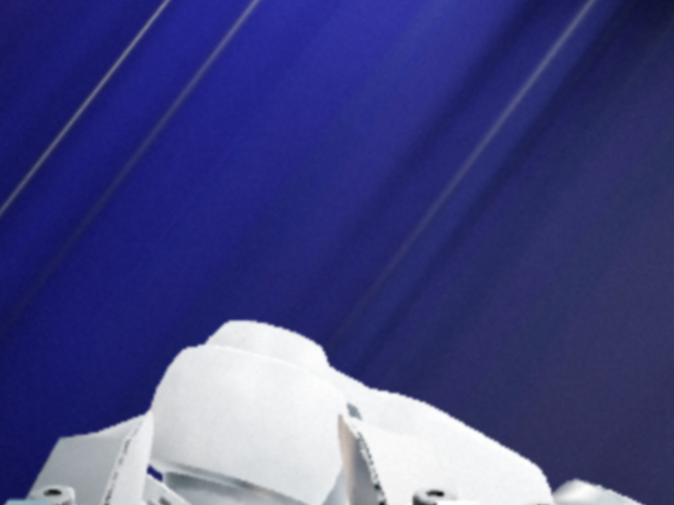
* **the surface at (446, 418) distance to camera (cm):** 47.2
* **gripper line-up move for the surface at (525, 468) (cm):** right by 16.1, down by 14.1
* **the surface at (446, 418) lateral side vs the fingertips:** right
